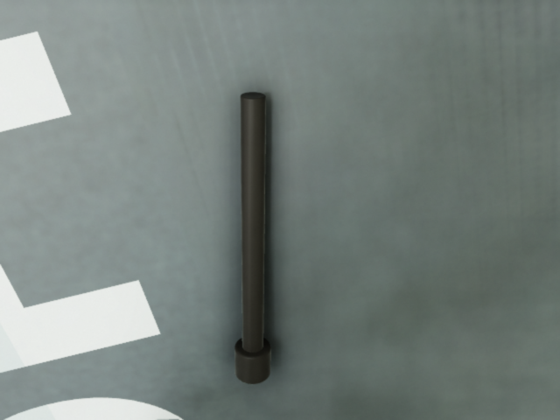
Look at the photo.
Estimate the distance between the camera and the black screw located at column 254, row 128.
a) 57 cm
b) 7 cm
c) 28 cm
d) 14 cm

b) 7 cm

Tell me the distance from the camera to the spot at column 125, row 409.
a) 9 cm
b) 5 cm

a) 9 cm

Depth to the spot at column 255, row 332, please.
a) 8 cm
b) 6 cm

a) 8 cm

